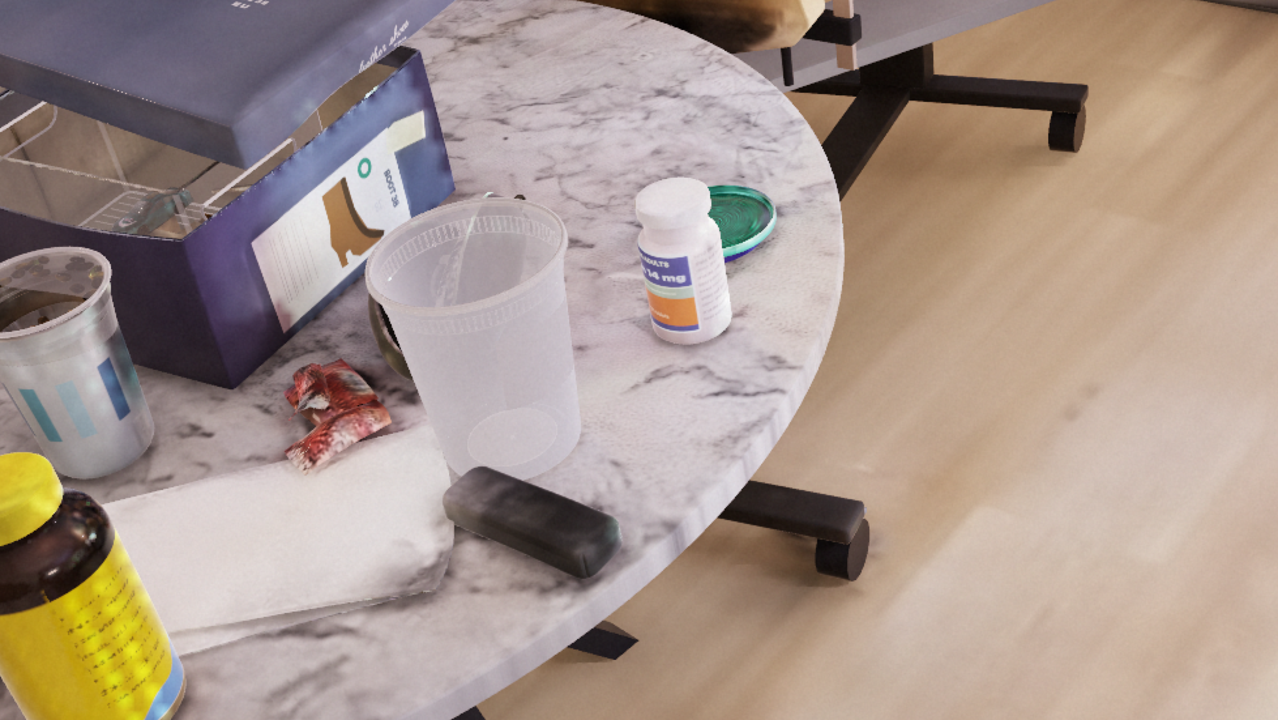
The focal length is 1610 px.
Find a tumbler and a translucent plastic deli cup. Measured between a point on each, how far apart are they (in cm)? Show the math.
Tumbler: pixel (81, 396), depth ≈ 99.5 cm
Translucent plastic deli cup: pixel (461, 272), depth ≈ 97.7 cm
Offset in the image plane ≈ 24.8 cm
Depth offset = 99.5 − 97.7 = 1.8 cm
Straight-line distance = √(offset in the image plane² + depth offset²) = √(24.8² + 1.8²) = 24.9 cm
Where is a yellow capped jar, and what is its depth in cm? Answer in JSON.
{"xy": [86, 625], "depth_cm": 79.1}
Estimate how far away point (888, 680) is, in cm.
179.1
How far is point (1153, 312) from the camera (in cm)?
221.9
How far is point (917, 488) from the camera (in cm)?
202.5
